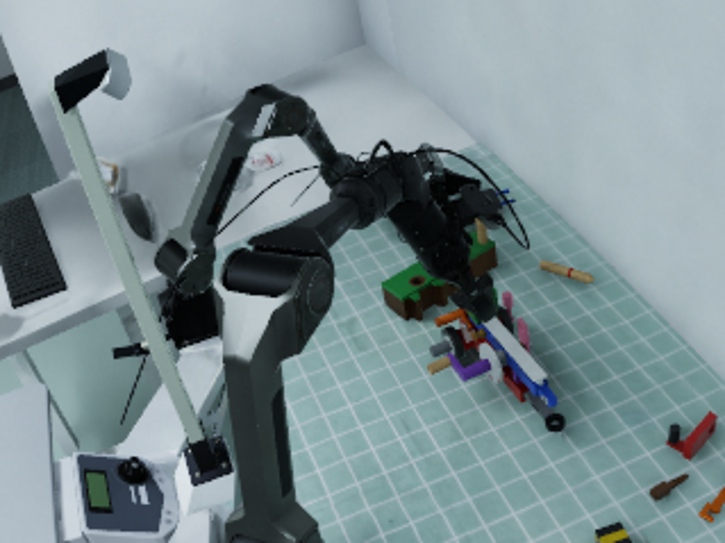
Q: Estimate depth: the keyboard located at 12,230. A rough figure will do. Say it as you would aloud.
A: one hundred eighty-four centimetres
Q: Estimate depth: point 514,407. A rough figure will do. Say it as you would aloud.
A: one hundred sixteen centimetres
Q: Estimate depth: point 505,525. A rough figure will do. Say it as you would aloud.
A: one hundred centimetres
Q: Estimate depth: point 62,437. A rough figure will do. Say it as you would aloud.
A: two hundred twenty-nine centimetres
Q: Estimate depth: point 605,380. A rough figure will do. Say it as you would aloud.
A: one hundred sixteen centimetres
